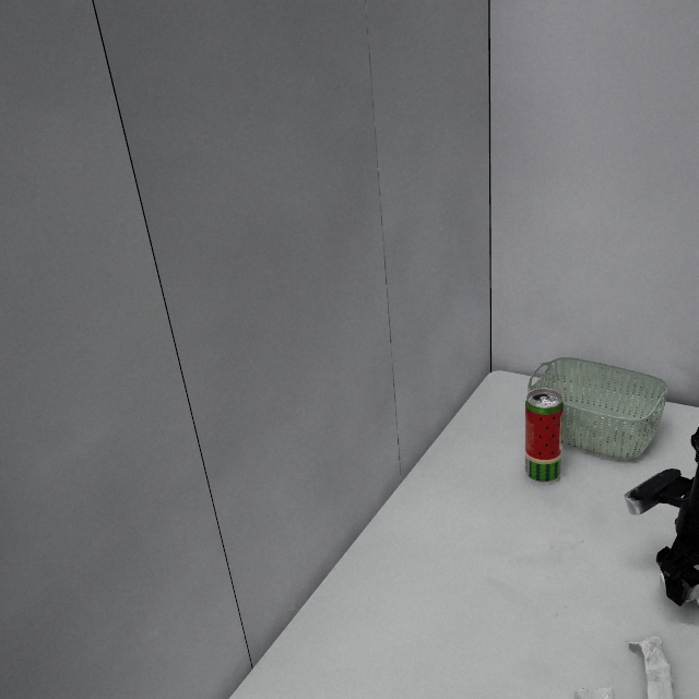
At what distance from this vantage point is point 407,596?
3.261 feet

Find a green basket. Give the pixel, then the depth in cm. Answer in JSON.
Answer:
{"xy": [617, 446], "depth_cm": 117.4}

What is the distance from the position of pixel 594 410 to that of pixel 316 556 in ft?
1.996

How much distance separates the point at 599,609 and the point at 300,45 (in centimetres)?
77.6

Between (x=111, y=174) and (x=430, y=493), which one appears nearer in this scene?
(x=111, y=174)

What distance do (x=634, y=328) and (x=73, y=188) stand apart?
102.9 centimetres

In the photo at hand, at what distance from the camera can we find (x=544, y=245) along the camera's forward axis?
132.7 centimetres

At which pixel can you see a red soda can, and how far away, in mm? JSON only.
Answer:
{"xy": [537, 451], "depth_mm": 1141}

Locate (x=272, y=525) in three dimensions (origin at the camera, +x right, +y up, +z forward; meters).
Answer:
(-0.095, -0.218, 0.905)

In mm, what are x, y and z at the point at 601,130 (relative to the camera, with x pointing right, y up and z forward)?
(409, 356, 1191)

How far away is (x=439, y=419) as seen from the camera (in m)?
1.311

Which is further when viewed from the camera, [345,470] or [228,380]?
[345,470]

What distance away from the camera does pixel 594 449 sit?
1.205m

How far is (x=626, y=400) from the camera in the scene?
1291mm

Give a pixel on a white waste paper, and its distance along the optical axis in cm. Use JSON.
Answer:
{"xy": [650, 650], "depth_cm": 84.5}

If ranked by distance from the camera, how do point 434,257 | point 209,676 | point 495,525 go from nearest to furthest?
1. point 209,676
2. point 495,525
3. point 434,257

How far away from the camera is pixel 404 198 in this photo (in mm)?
1054

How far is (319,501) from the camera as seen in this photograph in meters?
0.993

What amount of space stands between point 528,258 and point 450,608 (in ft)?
2.201

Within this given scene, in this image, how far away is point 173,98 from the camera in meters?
0.655
